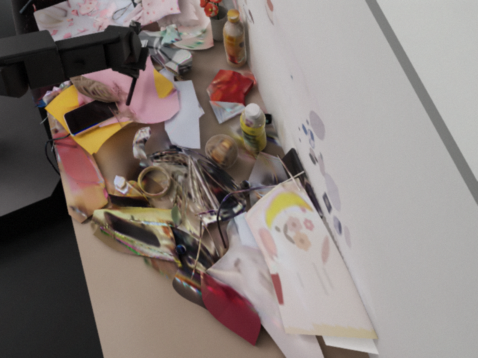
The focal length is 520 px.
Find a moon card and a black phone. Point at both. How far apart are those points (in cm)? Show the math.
Moon card: pixel (284, 226), depth ≈ 128.4 cm
Black phone: pixel (90, 115), depth ≈ 147.2 cm
Gap in the image plane ≈ 60.4 cm
Depth gap = 147.2 - 128.4 = 18.8 cm
Straight-line distance = sqrt(gap in the image plane^2 + depth gap^2) = sqrt(60.4^2 + 18.8^2) = 63.3 cm
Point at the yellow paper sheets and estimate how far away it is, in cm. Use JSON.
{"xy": [95, 137], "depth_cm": 145.7}
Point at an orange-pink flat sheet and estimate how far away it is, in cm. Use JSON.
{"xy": [84, 202], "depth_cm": 141.5}
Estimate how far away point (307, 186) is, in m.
1.27
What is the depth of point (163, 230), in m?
1.38
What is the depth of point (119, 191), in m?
1.43
